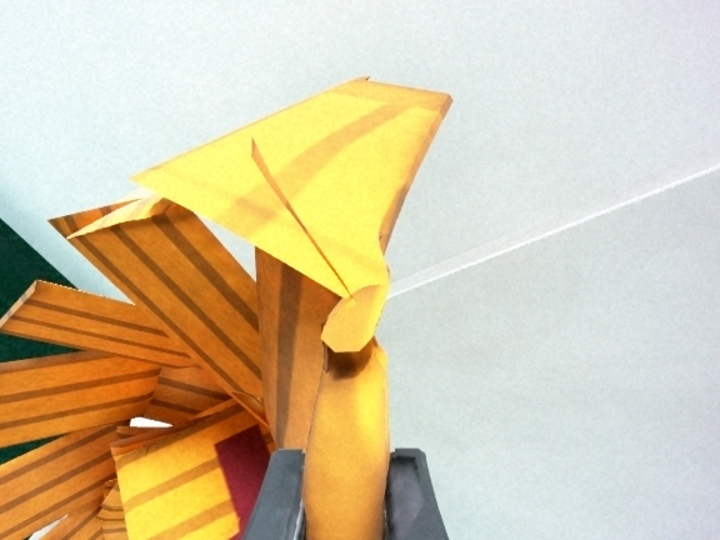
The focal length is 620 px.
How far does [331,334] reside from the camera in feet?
0.31

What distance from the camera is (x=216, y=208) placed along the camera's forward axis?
0.12m

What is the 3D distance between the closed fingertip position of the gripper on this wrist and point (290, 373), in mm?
38

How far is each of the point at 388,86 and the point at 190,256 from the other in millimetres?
69

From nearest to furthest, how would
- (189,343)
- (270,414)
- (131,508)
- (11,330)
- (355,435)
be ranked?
(355,435) < (270,414) < (189,343) < (11,330) < (131,508)

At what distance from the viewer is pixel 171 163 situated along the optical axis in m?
0.13

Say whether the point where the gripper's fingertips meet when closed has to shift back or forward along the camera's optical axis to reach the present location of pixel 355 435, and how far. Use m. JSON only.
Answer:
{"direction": "back", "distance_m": 0.018}

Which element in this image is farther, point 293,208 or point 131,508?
point 131,508

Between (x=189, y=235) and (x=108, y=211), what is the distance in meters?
0.03

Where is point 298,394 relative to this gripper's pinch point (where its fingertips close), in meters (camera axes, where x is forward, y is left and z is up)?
(0.031, 0.012, 0.009)

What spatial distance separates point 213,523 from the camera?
301mm

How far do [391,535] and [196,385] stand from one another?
27.6 centimetres

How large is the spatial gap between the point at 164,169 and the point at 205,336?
86 millimetres

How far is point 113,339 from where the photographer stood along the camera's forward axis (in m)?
0.26

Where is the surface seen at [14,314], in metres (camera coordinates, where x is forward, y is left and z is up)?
(0.236, 0.130, -0.017)

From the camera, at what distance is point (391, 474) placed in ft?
0.32

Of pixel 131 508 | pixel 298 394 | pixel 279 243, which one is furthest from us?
pixel 131 508

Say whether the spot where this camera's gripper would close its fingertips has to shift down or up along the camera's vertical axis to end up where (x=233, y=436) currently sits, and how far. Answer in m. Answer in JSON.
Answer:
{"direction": "down", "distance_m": 0.052}

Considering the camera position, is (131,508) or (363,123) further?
(131,508)

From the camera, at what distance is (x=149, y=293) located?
19.9cm

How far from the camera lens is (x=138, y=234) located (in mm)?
167

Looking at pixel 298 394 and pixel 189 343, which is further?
pixel 189 343

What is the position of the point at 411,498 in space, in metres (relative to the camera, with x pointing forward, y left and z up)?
(0.093, -0.008, -0.034)

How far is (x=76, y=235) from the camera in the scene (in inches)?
7.29

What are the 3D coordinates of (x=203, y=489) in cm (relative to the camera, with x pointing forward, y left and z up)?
(31.4, 7.9, -11.0)

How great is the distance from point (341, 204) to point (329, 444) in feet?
0.16
